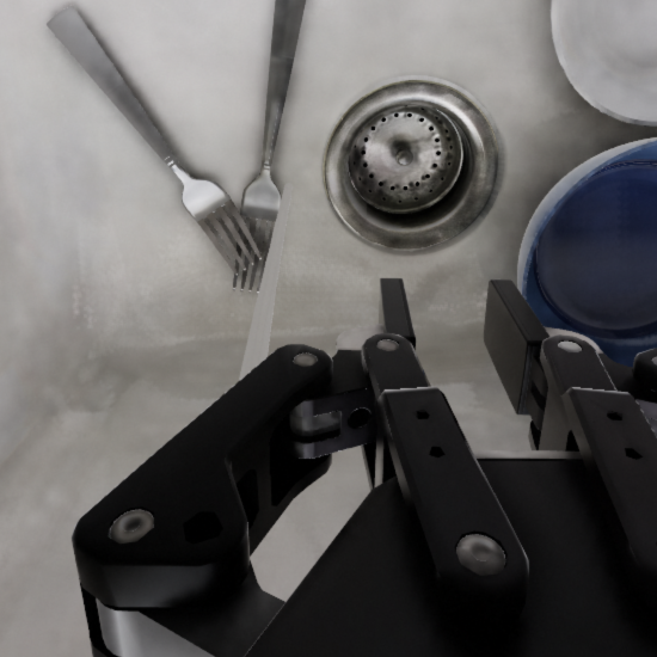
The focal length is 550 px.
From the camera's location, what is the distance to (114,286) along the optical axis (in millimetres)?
387

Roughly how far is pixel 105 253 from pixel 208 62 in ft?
0.48

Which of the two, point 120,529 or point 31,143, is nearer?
point 120,529

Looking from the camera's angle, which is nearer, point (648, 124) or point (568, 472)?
point (568, 472)

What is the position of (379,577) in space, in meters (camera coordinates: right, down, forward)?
(0.007, 0.031, 0.081)

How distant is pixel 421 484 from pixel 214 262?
31.7cm

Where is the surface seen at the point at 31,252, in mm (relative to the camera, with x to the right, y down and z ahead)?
(-185, -52, 352)

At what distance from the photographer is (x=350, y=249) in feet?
1.23

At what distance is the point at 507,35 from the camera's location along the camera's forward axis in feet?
1.00

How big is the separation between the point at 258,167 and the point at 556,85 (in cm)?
19.6

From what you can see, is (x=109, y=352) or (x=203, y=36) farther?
(x=109, y=352)

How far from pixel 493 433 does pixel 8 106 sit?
35.9 centimetres

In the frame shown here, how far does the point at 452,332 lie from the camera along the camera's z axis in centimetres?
40.0

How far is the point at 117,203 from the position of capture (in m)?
0.36

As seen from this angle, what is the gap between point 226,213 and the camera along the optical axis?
36.0 cm

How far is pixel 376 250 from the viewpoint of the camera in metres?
0.38

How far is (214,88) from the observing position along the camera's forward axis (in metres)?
0.33

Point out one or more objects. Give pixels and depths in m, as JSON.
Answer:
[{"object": "fork", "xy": [206, 201], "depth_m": 0.355}]
